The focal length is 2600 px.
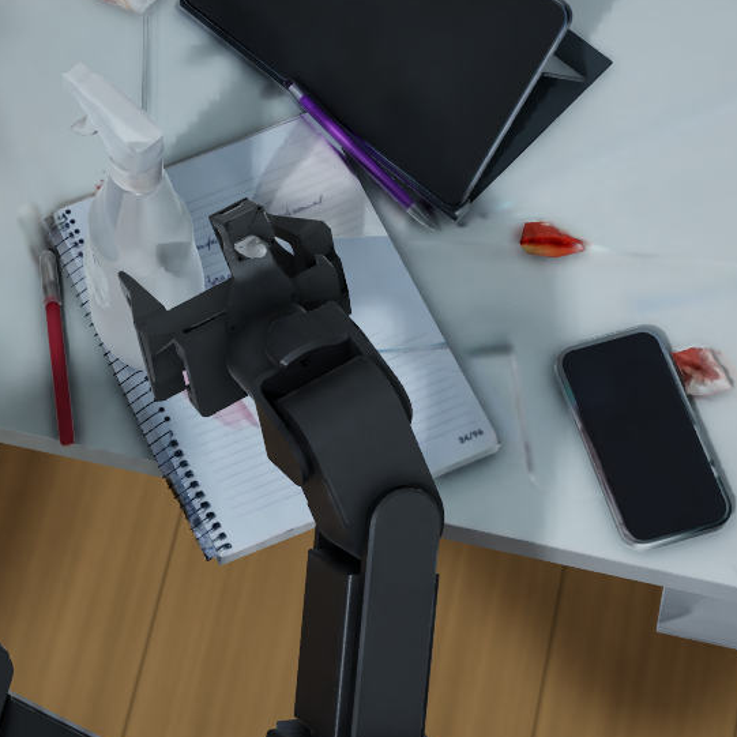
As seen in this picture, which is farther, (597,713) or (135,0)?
(597,713)

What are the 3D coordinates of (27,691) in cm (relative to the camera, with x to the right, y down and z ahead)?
(-32.2, 30.5, 245.9)

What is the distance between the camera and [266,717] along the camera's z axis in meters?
2.46

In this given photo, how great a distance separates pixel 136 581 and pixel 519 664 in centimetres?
37.8

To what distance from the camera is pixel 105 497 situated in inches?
100.42

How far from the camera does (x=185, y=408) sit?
1725mm

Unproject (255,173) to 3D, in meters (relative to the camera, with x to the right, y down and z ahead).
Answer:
(-0.079, -0.136, 1.808)

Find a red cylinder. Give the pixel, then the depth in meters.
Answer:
[64, 422], 1.718 meters

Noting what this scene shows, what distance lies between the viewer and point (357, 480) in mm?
1431

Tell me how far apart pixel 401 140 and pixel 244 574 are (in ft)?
2.67

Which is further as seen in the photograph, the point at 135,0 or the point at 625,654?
the point at 625,654

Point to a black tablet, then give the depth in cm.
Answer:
[378, 7], 179.3 cm

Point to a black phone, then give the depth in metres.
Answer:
(638, 405), 1.752 metres

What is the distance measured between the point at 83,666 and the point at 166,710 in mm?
90

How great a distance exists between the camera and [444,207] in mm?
1810

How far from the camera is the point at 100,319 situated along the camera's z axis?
1.71 metres

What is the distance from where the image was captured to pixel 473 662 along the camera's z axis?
98.51 inches

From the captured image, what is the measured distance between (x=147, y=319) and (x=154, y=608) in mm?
1060

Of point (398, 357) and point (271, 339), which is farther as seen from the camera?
point (398, 357)

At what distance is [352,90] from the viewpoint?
182.0 cm
